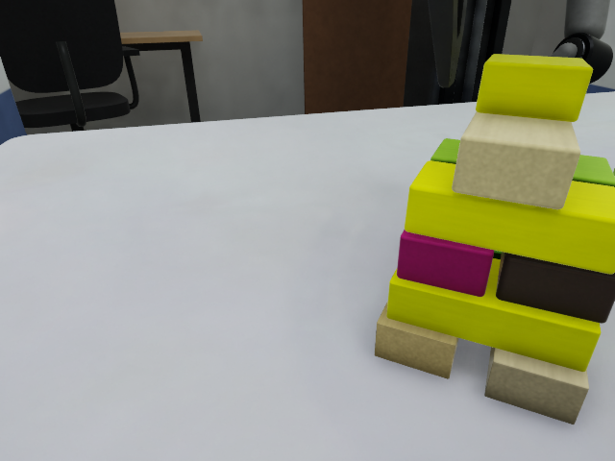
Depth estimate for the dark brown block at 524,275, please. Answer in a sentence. I'd estimate 117mm.
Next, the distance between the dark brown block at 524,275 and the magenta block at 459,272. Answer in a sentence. They're about 17mm apart.
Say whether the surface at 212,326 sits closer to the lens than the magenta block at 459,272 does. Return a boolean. false
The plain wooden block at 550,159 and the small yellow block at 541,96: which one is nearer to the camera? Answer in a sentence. I'd say the plain wooden block.
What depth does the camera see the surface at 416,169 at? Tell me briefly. Maybe 313mm.
